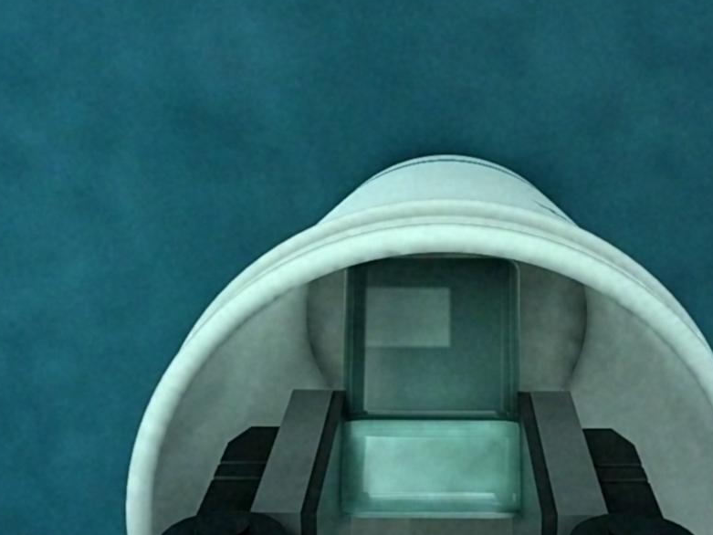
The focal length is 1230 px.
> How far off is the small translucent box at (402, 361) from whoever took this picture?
6.0 inches
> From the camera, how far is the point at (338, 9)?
9.0 inches
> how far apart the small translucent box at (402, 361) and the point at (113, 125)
4.2 inches
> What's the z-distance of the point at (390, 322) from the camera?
6.0 inches
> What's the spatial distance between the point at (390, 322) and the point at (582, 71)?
3.7 inches
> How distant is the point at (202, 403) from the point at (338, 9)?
3.8 inches
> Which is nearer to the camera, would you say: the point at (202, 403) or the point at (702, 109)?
the point at (202, 403)
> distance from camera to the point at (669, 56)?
8.9 inches
